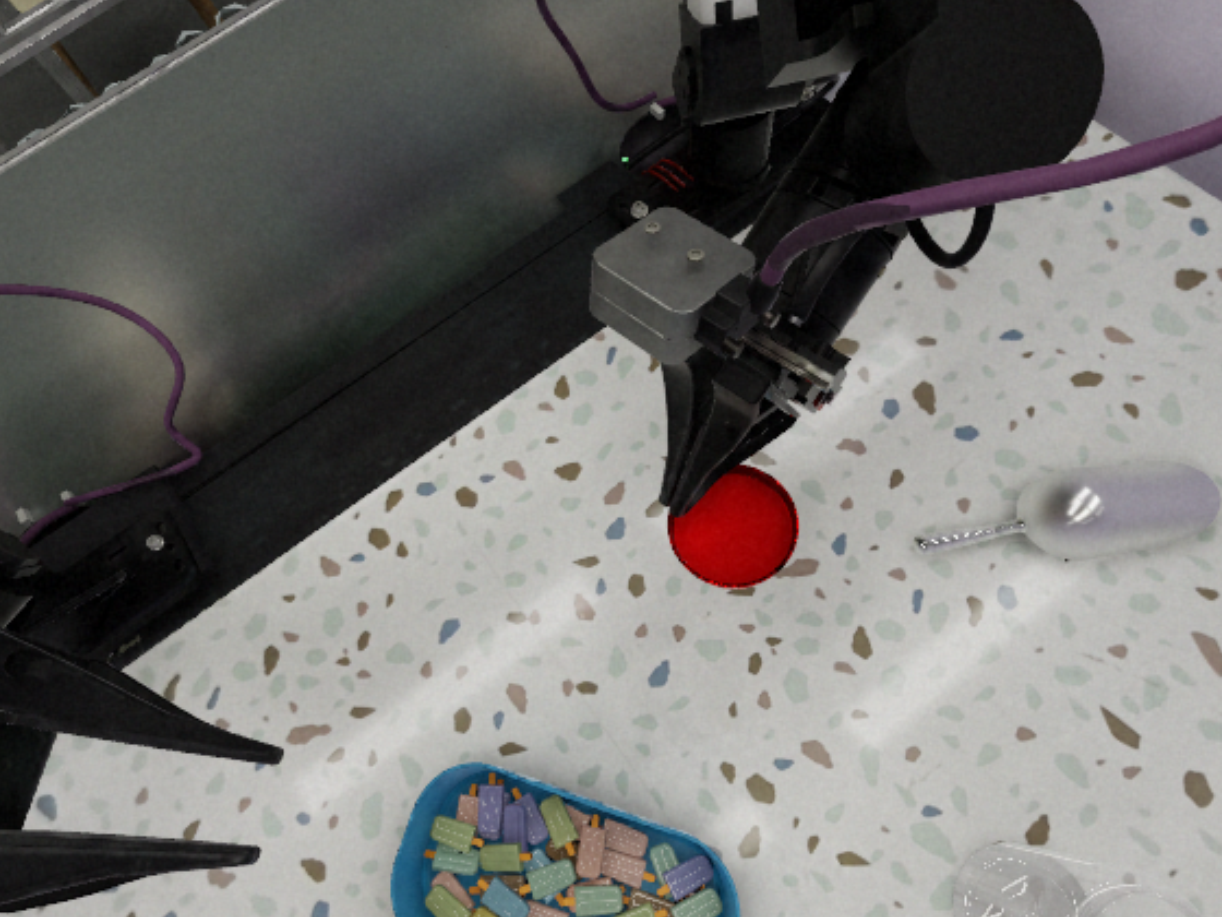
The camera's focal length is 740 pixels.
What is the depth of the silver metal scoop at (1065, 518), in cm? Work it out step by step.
Actual span ~ 5.7 cm
Opposite edges: (1060, 469), (1070, 560)
Apparent span = sqrt((1070 - 1060)**2 + (560 - 469)**2) = 92 px
Distance from the camera = focal length * actual span / apparent span = 740 * 5.7 / 92 = 45.8 cm
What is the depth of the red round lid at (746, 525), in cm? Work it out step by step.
Actual span ~ 6.4 cm
Opposite edges: (685, 567), (789, 497)
Apparent span = sqrt((789 - 685)**2 + (567 - 497)**2) = 125 px
Distance from the camera = focal length * actual span / apparent span = 740 * 6.4 / 125 = 37.9 cm
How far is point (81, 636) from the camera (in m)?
0.506
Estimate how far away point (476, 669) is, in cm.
49.5
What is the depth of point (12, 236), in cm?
69.8
